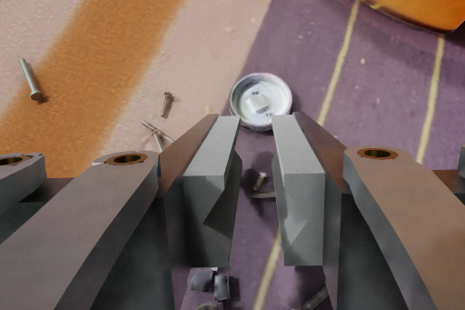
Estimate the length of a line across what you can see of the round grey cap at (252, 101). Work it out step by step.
Actual span ≈ 2.7 cm
Edge pixels: (229, 101), (292, 101)
Apparent span = 292 − 229 = 63 px
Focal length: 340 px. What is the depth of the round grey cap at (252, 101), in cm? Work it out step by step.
Distance = focal length × actual span ÷ apparent span = 340 × 2.7 ÷ 63 = 14.6 cm
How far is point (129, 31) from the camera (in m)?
0.169
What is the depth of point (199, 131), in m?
0.094
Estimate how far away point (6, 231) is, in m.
0.050
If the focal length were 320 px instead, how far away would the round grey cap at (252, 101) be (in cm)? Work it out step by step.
Distance = focal length × actual span ÷ apparent span = 320 × 2.7 ÷ 63 = 13.7 cm
